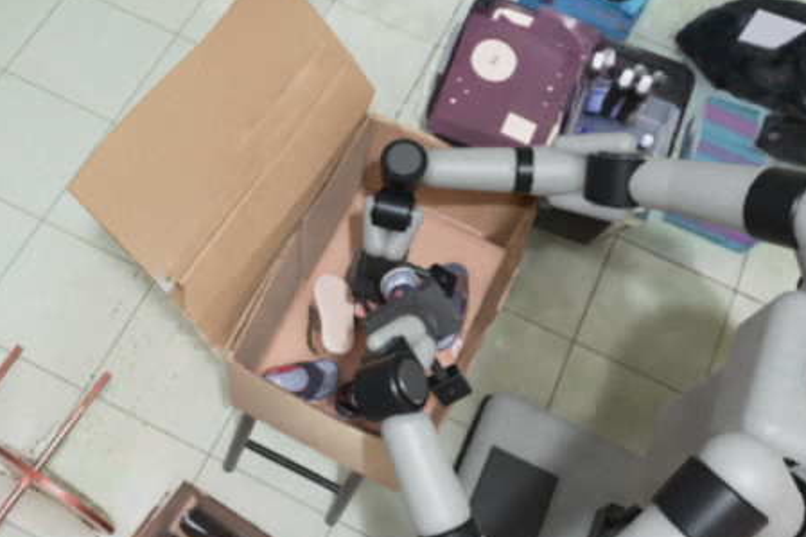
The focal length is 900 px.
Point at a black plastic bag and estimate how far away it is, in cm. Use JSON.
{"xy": [760, 47], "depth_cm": 240.5}
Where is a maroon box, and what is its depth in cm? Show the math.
Pixel: (528, 69)
Opposite edges: (456, 55), (572, 100)
Size in the image = √((572 − 456)² + (100 − 55)²) = 124 px
True size ≈ 29.0 cm
Distance = focal length × true size / size in the image = 900 × 29.0 / 124 = 210.5 cm
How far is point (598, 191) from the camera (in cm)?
116.1
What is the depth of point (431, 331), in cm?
104.1
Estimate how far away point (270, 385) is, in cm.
122.0
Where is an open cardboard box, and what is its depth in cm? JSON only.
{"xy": [203, 512], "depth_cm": 197.7}
